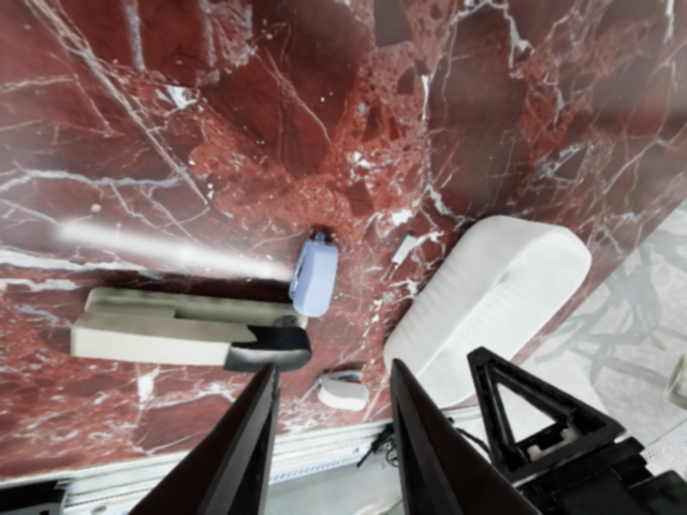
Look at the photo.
As far as I can tell, the blue small stapler at (321, 274) is 18.0 centimeters from the camera.
The depth of the spot at (105, 252) is 15.0 centimeters.
The depth at the spot at (365, 117) is 16.6 centimeters.
The direct distance between the white small stapler at (331, 390) and the spot at (365, 117) works out to 27.6 centimeters.
